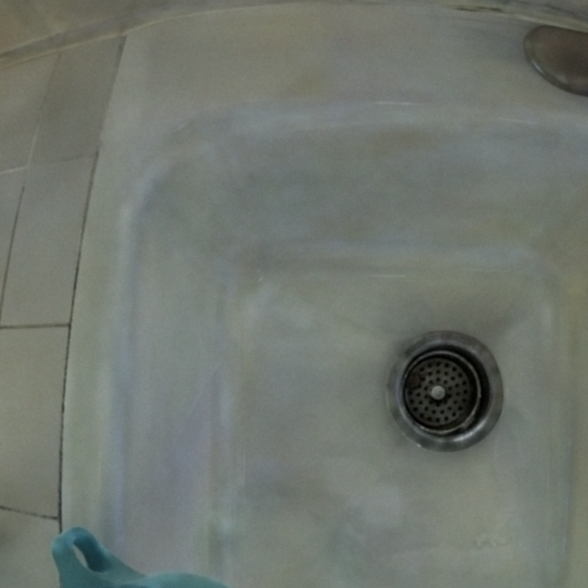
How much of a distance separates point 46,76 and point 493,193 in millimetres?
356

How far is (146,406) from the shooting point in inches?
10.93

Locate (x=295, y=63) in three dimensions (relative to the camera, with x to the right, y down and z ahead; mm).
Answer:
(2, -150, 286)

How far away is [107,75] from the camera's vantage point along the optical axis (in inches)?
12.16

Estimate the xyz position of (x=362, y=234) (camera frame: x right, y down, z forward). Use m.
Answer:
(0.061, -0.054, 0.424)

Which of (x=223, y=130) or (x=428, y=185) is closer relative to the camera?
(x=223, y=130)

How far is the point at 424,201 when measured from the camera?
0.363m

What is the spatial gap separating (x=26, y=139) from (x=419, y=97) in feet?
0.885

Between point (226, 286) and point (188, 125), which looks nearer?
point (188, 125)

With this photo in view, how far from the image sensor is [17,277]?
270mm

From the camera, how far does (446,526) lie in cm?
38.6

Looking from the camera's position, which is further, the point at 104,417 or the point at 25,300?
the point at 25,300

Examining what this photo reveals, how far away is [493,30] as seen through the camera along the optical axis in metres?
0.285

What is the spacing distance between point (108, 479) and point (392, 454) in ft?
0.875

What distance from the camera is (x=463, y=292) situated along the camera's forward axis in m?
0.442

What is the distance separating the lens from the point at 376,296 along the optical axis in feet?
1.473

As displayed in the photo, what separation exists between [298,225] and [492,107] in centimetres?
19.5
